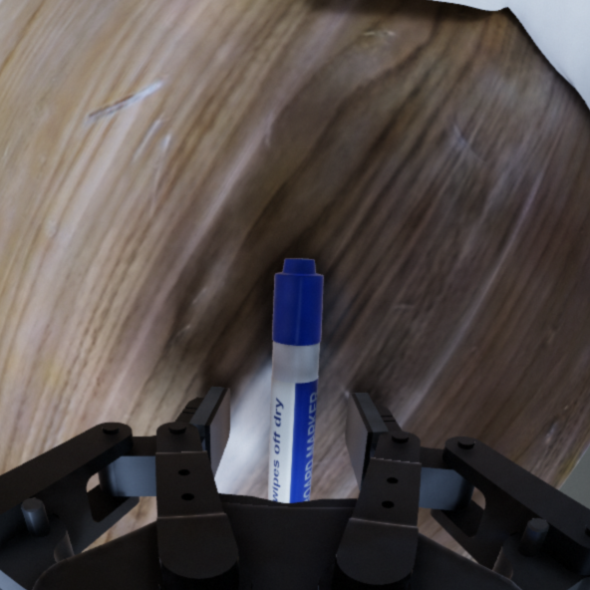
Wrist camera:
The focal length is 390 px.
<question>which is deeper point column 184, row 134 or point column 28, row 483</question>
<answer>point column 184, row 134</answer>
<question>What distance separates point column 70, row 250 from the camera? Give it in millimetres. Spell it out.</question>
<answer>one hundred forty-three millimetres</answer>
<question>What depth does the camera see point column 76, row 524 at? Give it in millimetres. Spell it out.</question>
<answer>seventy-four millimetres</answer>
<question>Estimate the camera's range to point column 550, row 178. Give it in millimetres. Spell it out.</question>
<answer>one hundred forty-two millimetres</answer>
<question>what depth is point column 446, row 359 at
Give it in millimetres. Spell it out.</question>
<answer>one hundred fifty millimetres</answer>
